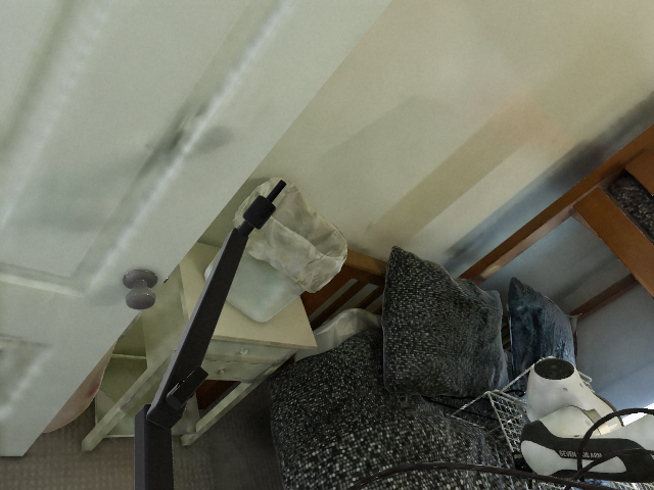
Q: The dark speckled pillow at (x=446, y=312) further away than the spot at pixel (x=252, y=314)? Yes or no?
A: yes
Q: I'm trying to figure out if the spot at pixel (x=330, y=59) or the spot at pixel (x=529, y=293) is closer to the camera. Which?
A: the spot at pixel (x=330, y=59)
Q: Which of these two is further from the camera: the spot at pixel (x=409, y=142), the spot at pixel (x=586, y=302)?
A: the spot at pixel (x=586, y=302)
